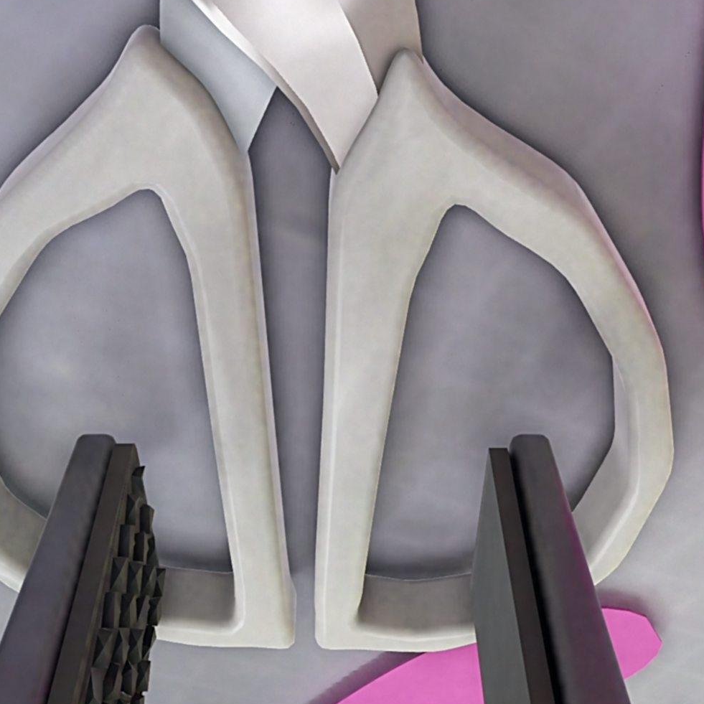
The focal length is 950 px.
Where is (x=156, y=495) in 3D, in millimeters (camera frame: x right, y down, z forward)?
(-27, 20, 131)

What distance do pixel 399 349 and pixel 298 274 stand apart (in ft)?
0.051

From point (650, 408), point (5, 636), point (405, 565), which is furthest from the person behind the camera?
point (405, 565)

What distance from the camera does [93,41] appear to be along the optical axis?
0.290 ft

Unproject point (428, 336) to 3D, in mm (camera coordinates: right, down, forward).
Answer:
(9, -2, 112)

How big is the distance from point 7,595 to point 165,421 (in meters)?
0.047

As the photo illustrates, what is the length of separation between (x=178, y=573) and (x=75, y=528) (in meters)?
0.048

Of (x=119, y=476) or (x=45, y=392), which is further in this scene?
(x=45, y=392)

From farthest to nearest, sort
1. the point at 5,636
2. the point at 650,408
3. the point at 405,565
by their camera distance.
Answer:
the point at 405,565, the point at 650,408, the point at 5,636

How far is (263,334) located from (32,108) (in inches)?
1.29

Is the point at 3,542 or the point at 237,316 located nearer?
the point at 237,316

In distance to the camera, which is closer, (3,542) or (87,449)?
(87,449)

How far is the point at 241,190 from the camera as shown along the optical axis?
87 millimetres

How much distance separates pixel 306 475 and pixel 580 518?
0.121 ft

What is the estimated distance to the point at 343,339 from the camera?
9.7 cm

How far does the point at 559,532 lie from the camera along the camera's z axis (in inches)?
3.56

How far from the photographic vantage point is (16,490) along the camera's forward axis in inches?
5.10

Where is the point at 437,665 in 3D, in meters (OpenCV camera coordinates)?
(0.014, 0.050, 0.152)

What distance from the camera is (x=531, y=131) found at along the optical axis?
3.74 inches

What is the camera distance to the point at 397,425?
122 mm

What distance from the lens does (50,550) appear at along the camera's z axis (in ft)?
0.290

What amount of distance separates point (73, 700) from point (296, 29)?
0.059m

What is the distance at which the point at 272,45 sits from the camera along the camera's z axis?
3.15 inches
